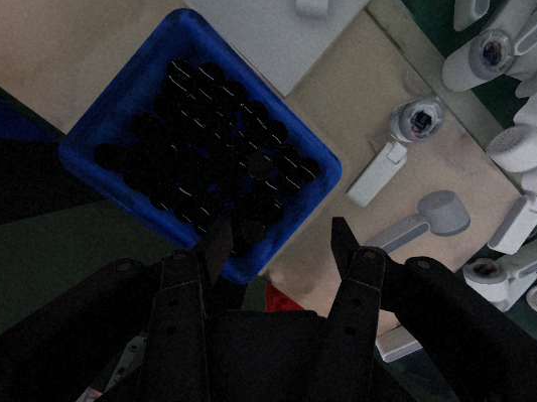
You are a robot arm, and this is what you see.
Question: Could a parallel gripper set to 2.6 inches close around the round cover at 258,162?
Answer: Yes

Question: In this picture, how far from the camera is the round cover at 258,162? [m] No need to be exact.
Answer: 0.28 meters

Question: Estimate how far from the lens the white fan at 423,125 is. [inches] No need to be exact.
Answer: 11 inches

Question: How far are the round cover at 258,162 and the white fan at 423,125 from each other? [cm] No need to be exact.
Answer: 23 centimeters

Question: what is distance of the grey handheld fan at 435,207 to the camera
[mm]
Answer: 304 millimeters

